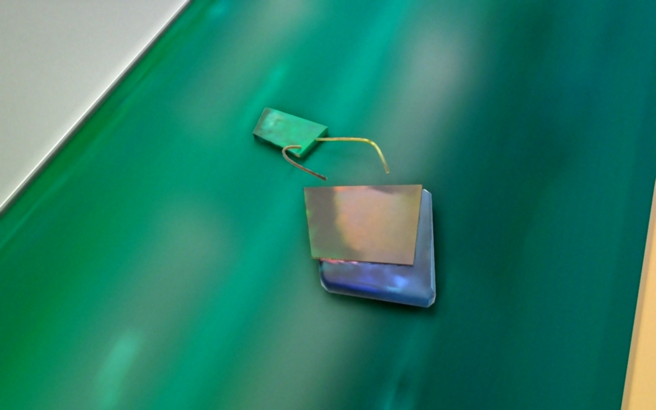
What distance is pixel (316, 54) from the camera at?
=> About 34.1 cm
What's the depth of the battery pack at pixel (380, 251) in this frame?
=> About 24.1 cm
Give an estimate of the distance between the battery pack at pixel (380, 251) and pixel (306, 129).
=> About 9.1 cm
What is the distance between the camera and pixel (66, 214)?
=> About 28.6 cm
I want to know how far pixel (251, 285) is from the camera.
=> About 25.4 cm
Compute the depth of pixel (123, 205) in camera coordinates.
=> About 28.6 cm
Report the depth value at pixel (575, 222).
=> About 25.9 cm
